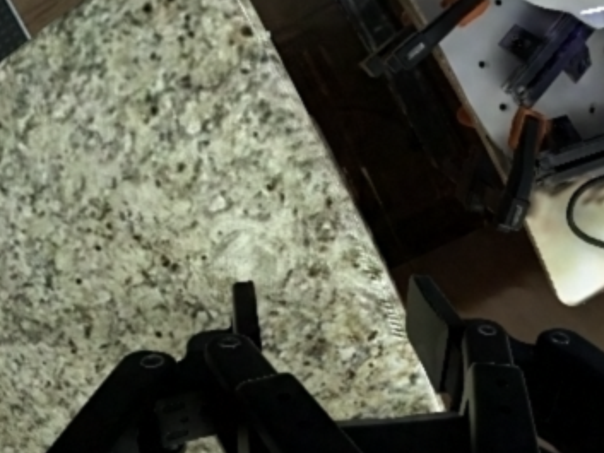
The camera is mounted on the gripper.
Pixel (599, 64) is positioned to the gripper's right.
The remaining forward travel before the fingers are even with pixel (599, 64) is 25 cm.
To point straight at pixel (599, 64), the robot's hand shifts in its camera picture up.
